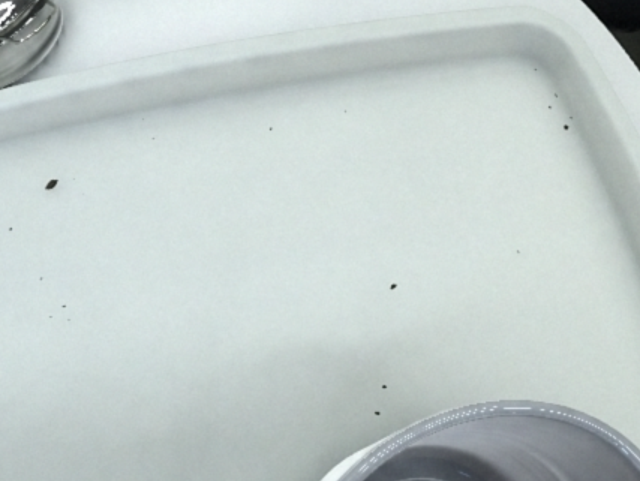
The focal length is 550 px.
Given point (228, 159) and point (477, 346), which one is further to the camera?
point (228, 159)

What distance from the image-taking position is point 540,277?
0.734ft

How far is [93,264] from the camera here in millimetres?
223

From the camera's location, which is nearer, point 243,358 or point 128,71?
point 243,358

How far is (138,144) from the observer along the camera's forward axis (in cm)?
24.8

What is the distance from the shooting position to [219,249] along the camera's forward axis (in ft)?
0.745

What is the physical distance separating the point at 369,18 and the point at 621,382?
0.748 ft

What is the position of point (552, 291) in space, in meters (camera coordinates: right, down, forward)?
(0.099, 0.023, 0.221)

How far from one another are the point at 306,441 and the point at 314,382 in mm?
23

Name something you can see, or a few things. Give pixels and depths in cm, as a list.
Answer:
- round metal cookware (17, 20): 24.4 cm

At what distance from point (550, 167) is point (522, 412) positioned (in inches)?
7.07

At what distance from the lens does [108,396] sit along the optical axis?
20.1cm

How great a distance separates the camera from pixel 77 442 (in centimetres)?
19.2

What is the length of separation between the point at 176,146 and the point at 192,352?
0.322ft

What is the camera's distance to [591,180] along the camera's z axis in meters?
0.243

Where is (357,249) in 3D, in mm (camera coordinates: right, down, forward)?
(16, 4, 228)

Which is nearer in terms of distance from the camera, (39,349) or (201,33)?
(39,349)

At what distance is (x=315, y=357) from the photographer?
210 mm
